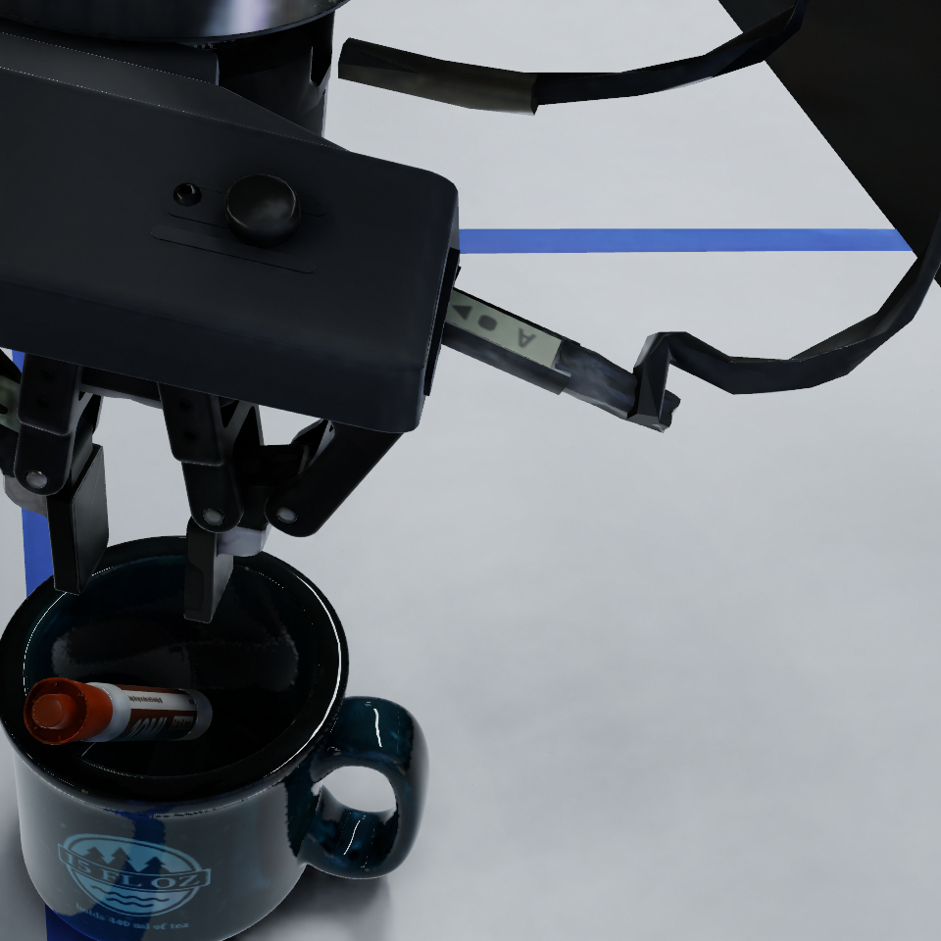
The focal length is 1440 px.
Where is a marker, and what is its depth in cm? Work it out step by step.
Position in the image: (131, 723)
Edges: (145, 740), (149, 687)
Size in pixels = √((149 - 145)² + (740 - 687)²) = 53 px
Real size ≈ 1.7 cm
Depth = focal length × real size / size in pixels = 1440 × 1.7 / 53 = 46.2 cm
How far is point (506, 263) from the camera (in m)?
0.792
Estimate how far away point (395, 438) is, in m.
0.332
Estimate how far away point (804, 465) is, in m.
0.719
